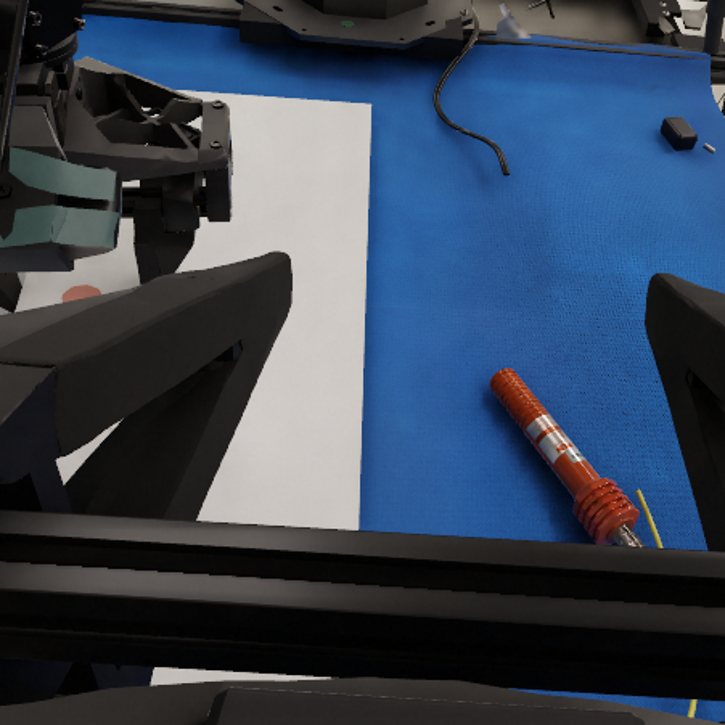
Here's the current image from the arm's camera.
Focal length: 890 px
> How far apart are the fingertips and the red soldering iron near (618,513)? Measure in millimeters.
299 mm, roughly.
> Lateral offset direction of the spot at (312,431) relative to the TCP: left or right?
From what I can see, left.
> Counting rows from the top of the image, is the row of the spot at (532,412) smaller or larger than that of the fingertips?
The row number is larger for the spot at (532,412).
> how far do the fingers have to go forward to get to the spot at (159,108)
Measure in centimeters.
About 22.6 cm along the axis.
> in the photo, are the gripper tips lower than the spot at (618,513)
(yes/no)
No.
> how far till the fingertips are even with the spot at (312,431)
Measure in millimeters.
The spot at (312,431) is 196 mm ahead.
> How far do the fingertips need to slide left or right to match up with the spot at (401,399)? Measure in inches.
Roughly 2.0 in left for the spot at (401,399).
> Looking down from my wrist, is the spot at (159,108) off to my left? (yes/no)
yes
